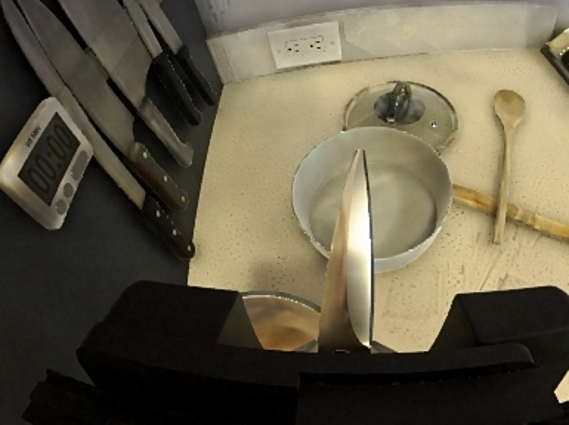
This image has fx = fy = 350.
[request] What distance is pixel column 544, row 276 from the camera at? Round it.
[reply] Roughly 12 in.
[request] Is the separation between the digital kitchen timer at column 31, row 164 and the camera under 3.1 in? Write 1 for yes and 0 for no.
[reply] 0
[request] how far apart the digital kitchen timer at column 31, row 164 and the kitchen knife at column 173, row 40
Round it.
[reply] Straight line: 12 in.
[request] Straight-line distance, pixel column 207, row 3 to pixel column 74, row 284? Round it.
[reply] About 20 in.
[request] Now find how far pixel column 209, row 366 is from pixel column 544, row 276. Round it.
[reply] Estimated: 16 in.
